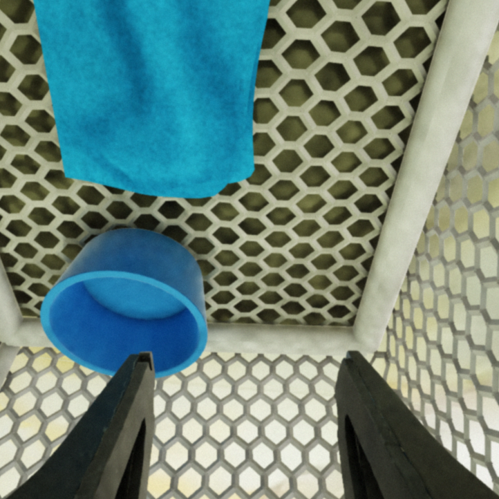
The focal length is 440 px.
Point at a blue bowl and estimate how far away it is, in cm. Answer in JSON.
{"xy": [111, 314], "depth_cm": 36.6}
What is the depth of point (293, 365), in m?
0.389
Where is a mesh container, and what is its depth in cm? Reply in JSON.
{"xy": [347, 221], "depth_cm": 31.1}
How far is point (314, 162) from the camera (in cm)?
28.2
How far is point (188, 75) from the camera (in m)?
0.244
